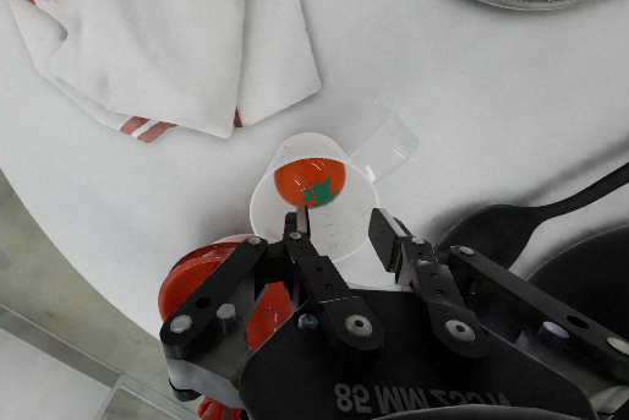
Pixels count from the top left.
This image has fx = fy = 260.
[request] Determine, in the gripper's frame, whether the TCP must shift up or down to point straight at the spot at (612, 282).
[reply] Down
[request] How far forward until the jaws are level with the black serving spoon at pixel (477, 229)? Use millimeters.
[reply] ~82 millimeters
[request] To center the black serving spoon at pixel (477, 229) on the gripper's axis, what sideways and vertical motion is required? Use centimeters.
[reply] Right: 15.5 centimeters; down: 5.1 centimeters
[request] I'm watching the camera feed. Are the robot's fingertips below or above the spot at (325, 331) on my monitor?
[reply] Above
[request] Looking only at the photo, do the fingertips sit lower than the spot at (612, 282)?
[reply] No
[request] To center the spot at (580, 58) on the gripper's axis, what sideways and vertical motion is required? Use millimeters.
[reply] Right: 179 millimeters; up: 98 millimeters
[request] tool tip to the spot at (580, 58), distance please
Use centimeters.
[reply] ~21.6 centimeters
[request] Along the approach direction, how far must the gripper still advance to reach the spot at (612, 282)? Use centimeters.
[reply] ~2.8 centimeters
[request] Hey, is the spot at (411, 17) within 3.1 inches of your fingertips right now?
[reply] No
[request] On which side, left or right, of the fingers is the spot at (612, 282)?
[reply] Right
